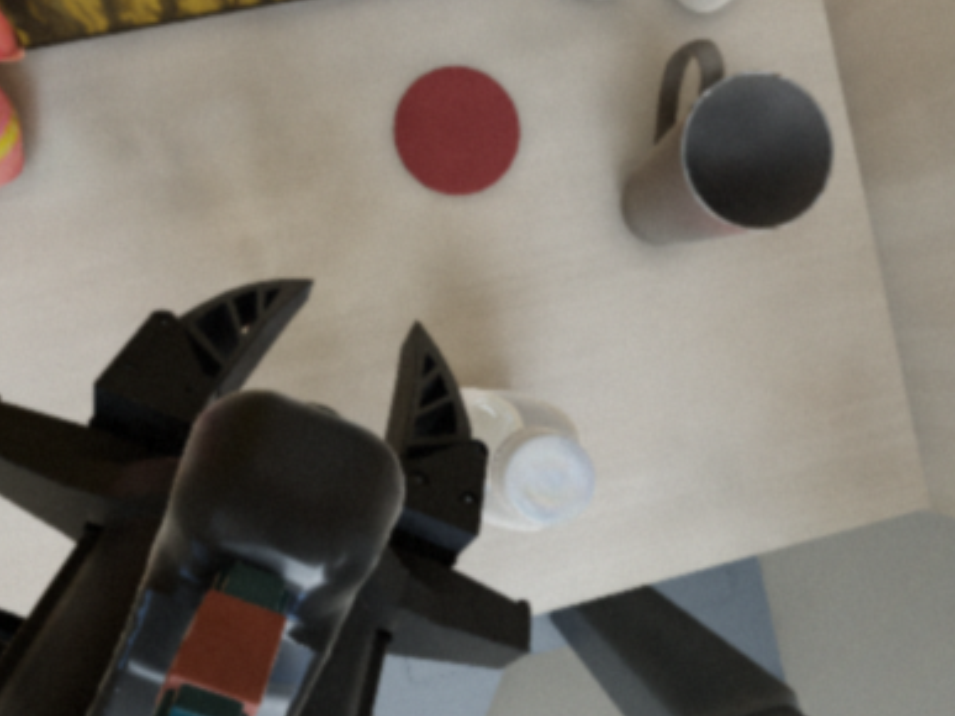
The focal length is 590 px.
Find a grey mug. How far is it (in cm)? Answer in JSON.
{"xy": [734, 166], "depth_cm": 39.1}
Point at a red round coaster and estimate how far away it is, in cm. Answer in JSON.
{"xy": [475, 146], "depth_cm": 41.2}
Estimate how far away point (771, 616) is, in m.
1.17
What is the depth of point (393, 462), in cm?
9.0
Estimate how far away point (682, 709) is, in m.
0.58
